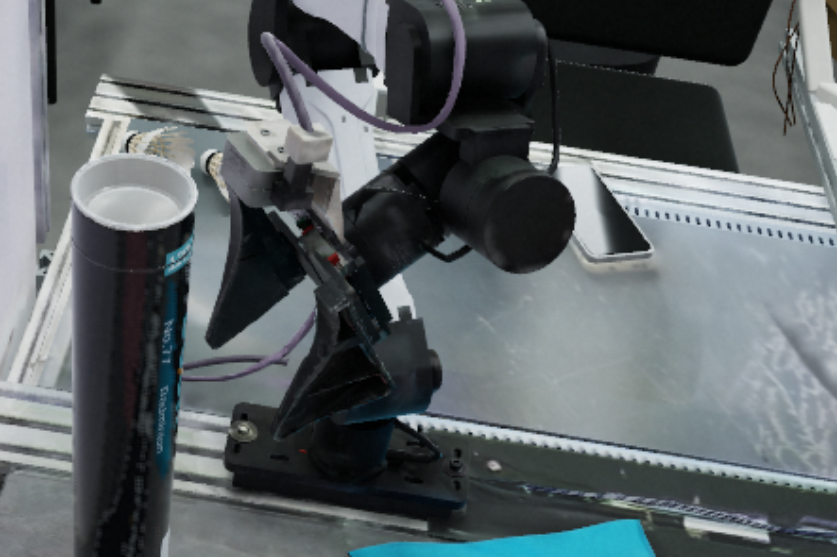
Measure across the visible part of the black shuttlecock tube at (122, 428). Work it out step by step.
True size ~ 6.3 cm
Edge pixels: (71, 425), (177, 432)
Size in pixels = sqrt((177 - 71)**2 + (432 - 425)**2) = 106 px
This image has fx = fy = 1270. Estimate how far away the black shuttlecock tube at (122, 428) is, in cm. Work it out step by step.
Distance = focal length * true size / size in pixels = 1270 * 6.3 / 106 = 75.5 cm
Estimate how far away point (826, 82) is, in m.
1.51
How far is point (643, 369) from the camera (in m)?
1.19
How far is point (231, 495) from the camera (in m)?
1.03
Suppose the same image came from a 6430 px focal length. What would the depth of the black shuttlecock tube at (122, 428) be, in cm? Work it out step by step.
Distance = focal length * true size / size in pixels = 6430 * 6.3 / 106 = 382.2 cm
